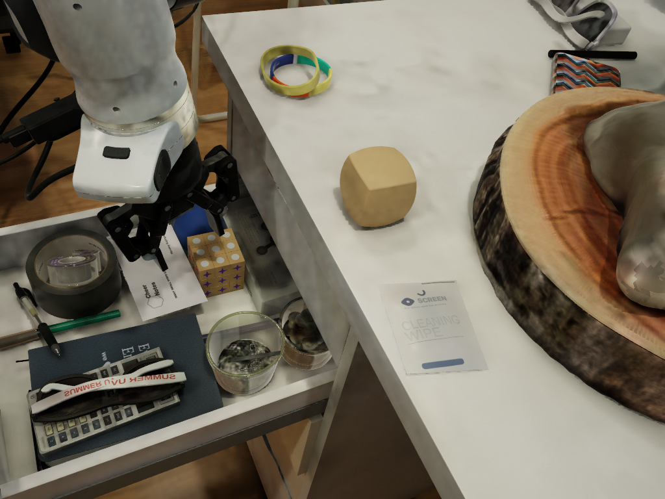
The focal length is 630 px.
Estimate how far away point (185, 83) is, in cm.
50.1
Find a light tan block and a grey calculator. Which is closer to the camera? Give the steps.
Light tan block: at (369, 198), depth ~ 51.1 cm
Grey calculator: at (59, 435), depth ~ 60.0 cm
Compare the depths: 51.1 < 60.0
Closer to the camera: light tan block
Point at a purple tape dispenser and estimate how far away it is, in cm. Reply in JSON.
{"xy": [81, 268], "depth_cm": 69.9}
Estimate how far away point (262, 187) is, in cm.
71.6
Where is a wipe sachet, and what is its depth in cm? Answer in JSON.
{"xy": [422, 339], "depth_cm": 47.5}
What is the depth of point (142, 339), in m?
0.692
